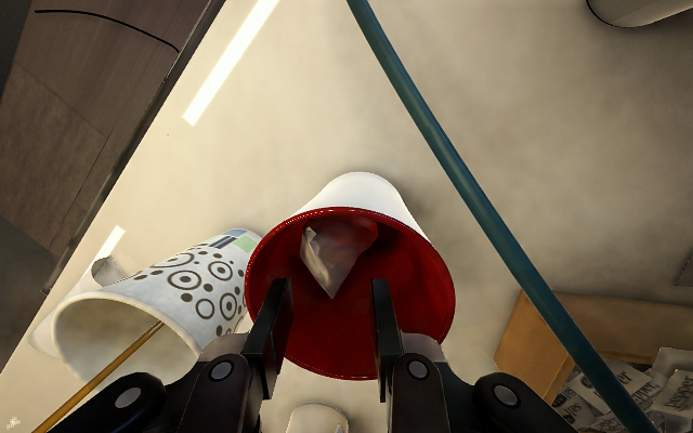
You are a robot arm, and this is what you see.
What's the camera-distance offset of the point at (88, 15) beyond the point at (115, 303)? Reply in plain English.
Answer:
The gap is 80.5 cm.
Find the distance between the point at (225, 234) and the camera. Reply in plain English.
Answer:
It's roughly 20.6 cm from the lens.
How far off is the point at (632, 278) from whoever took this picture? Reply in plain English.
Answer:
20.0 cm or so.
Depth comparison between the cable located at (545, 297) and the point at (556, 369): which is farther? Reply in plain English.
Answer:
Probably the point at (556, 369).
Taking depth into account, what's the distance between the cable located at (545, 297) and the point at (103, 327)? Reply in plain English.
Answer:
It's about 23.6 cm.
